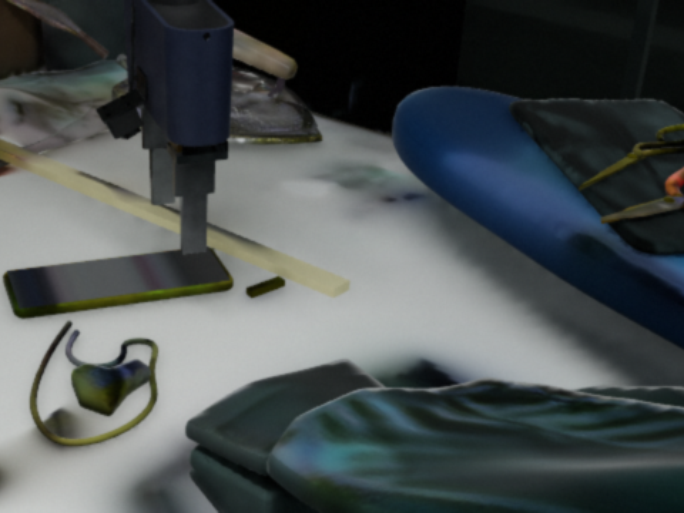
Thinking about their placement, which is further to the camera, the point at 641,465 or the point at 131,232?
the point at 131,232

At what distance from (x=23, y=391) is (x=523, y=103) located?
1.589ft

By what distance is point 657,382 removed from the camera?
875mm

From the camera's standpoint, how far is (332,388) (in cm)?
73.4

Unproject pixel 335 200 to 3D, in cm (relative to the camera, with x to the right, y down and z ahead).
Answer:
(-0.6, -5.5, 112.3)

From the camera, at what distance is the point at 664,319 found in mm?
744

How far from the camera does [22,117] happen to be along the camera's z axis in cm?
121.0

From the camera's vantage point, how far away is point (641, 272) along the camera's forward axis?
759 millimetres

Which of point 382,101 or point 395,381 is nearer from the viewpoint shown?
point 395,381

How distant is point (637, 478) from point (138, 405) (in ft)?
1.327

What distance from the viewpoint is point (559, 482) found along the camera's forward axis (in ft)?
1.691

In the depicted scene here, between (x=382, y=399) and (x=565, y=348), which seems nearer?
(x=382, y=399)

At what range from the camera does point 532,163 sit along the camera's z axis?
2.966 ft

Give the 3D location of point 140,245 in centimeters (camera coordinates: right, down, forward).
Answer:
(-17.8, -0.9, 101.2)

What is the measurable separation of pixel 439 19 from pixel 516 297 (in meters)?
1.396

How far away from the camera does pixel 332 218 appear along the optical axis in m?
1.086

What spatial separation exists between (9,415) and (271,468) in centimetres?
24.2
